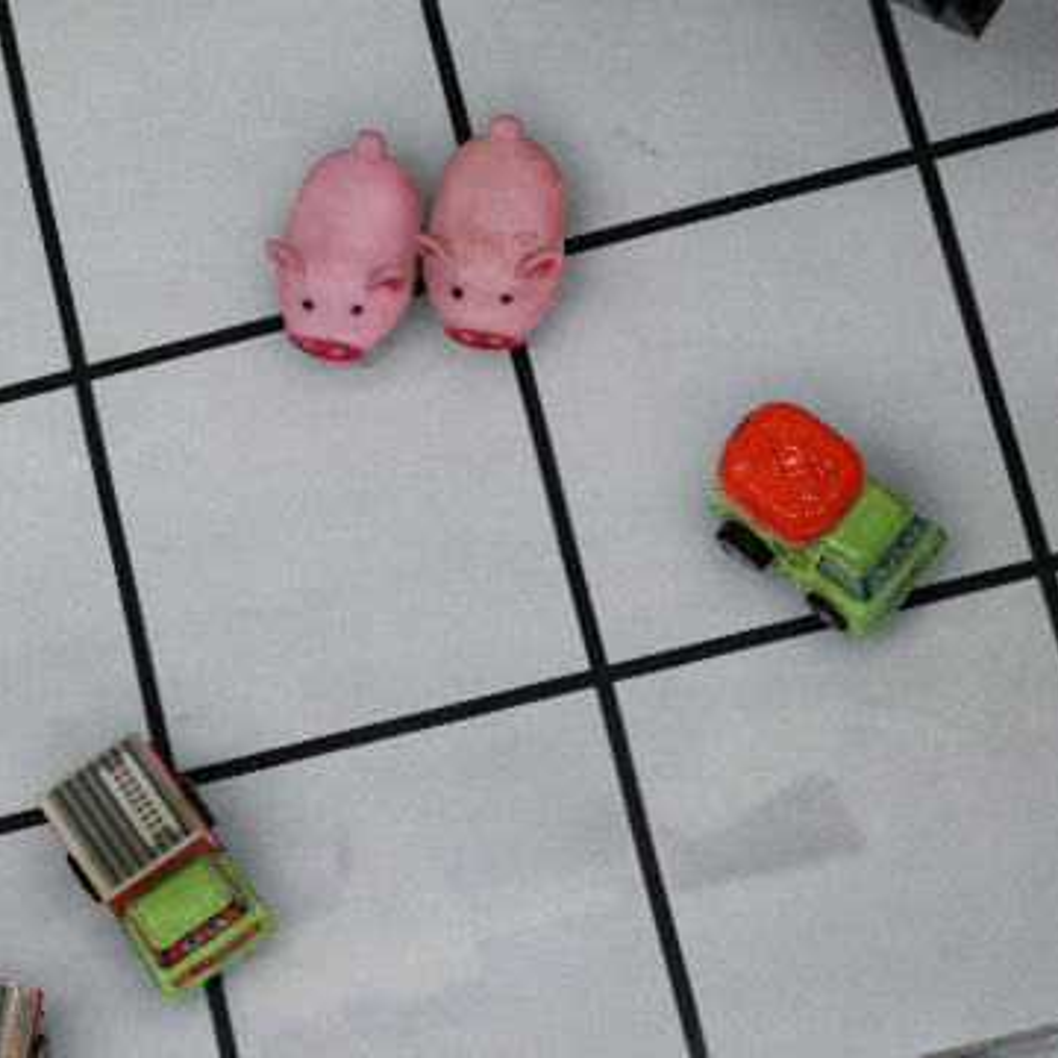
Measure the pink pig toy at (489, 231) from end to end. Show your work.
True size ≈ 5.2 cm
Edge pixels: (485, 349), (494, 118)
Apparent size = √((494 − 485)² + (349 − 118)²) = 231 px
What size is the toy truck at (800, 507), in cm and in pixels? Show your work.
True size ≈ 5.4 cm
Edge pixels: (723, 445), (908, 593)
Apparent size = √((908 − 723)² + (593 − 445)²) = 237 px
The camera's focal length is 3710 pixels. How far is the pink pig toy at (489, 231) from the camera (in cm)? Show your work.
Distance from the camera = focal length × true size / apparent size = 3710 × 5.2 / 231 = 83.5 cm
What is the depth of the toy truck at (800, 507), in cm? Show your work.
Distance from the camera = focal length × true size / apparent size = 3710 × 5.4 / 237 = 84.5 cm
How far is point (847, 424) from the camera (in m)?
0.830
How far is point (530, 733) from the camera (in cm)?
82.4
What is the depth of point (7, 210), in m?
0.878
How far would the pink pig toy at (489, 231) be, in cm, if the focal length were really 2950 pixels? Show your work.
Distance from the camera = focal length × true size / apparent size = 2950 × 5.2 / 231 = 66.4 cm
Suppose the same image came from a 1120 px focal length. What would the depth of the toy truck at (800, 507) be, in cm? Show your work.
Distance from the camera = focal length × true size / apparent size = 1120 × 5.4 / 237 = 25.5 cm
